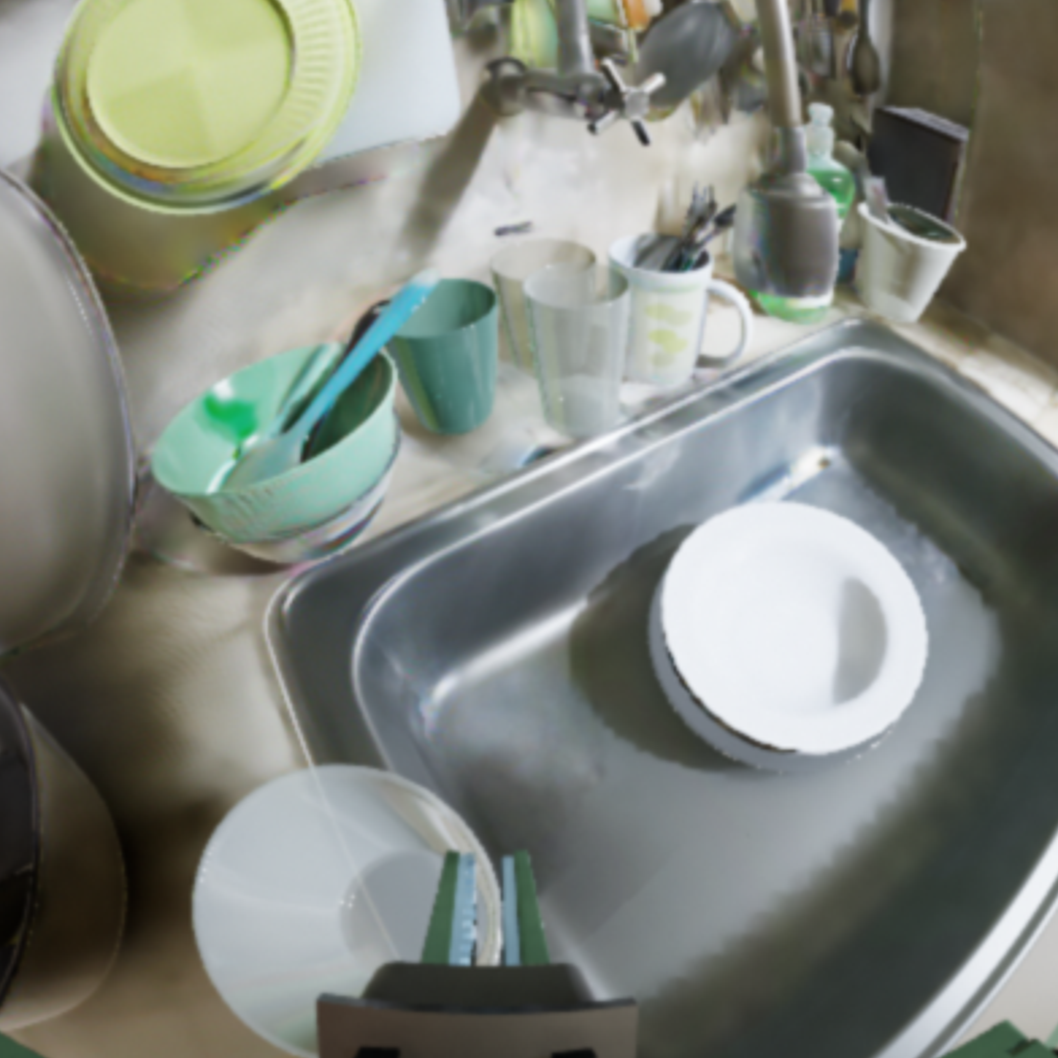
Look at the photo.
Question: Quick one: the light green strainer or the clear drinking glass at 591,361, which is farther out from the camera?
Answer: I think the clear drinking glass.

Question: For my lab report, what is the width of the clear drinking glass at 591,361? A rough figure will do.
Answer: Somewhere near 6 cm.

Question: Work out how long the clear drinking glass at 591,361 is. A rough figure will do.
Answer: Roughly 12 cm at its longest.

